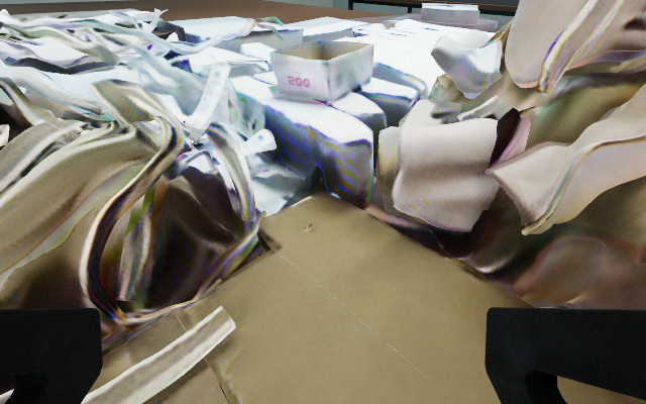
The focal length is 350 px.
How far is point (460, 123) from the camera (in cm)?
29.8
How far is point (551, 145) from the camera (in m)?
0.258
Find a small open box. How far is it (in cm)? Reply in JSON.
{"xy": [297, 72], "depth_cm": 43.3}
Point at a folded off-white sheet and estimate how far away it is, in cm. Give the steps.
Position in the image: (458, 153)
Opposite edges: (445, 124), (445, 229)
Size in the image = 229 − 124 = 105 px
True size ≈ 9.3 cm
Depth = focal length × true size / size in the image = 350 × 9.3 / 105 = 31.0 cm
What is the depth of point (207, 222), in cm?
27.9
